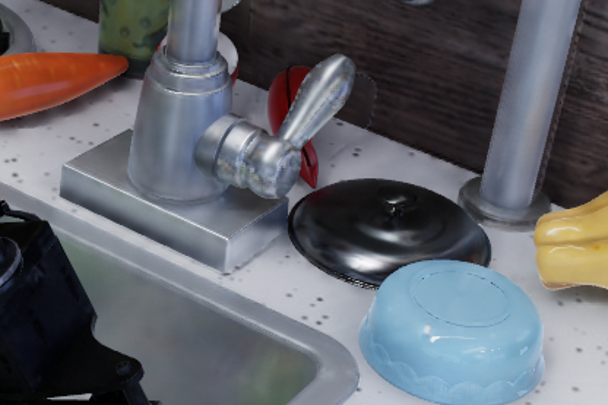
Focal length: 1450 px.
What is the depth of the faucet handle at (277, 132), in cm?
62.4
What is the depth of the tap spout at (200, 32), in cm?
60.9
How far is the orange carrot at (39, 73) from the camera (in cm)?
70.0
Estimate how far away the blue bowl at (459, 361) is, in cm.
58.0
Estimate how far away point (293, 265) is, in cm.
64.0
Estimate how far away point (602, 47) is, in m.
0.67
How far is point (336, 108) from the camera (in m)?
0.63
